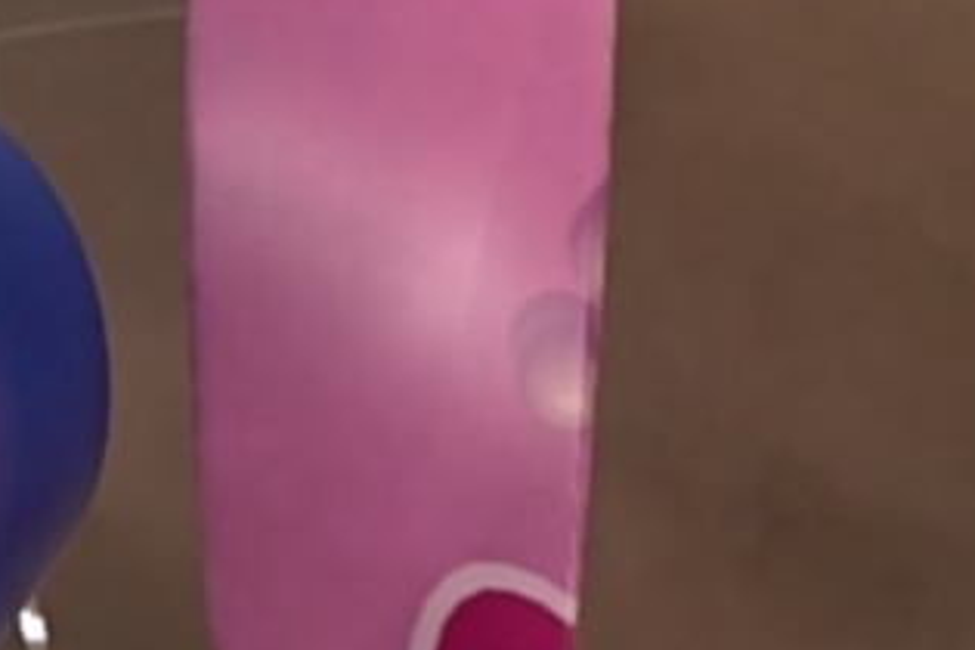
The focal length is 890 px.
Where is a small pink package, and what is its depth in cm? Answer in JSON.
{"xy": [385, 493], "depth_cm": 6.7}
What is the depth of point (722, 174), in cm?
18.1
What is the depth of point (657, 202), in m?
0.18
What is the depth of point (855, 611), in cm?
21.5
